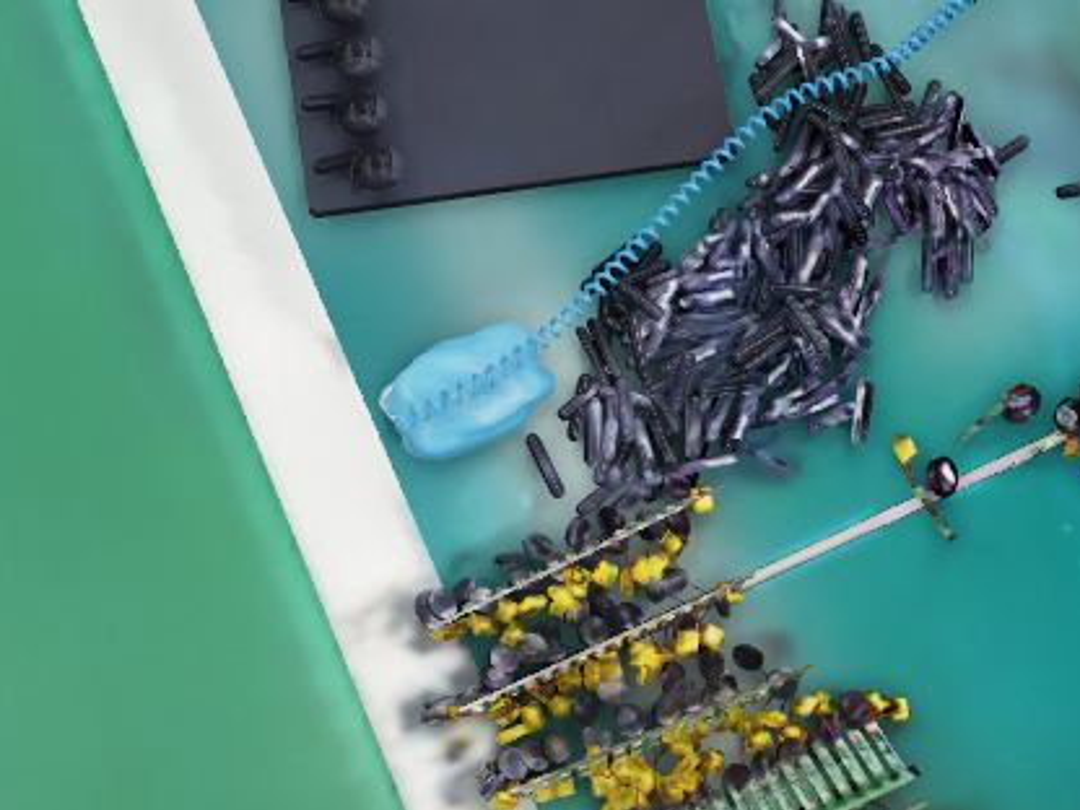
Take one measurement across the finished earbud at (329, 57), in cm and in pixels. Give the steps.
Physical size ≈ 3.6 cm
Opposite edges: (298, 57), (380, 57)
Size in pixels = 380 - 298 = 82 px
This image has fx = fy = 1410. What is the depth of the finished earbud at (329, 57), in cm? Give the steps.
Depth = focal length * physical size / size in pixels = 1410 * 3.6 / 82 = 61.9 cm
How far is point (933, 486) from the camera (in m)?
0.58
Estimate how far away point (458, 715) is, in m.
0.54
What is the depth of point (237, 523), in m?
0.56
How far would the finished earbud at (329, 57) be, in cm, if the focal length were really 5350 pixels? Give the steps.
Depth = focal length * physical size / size in pixels = 5350 * 3.6 / 82 = 234.9 cm
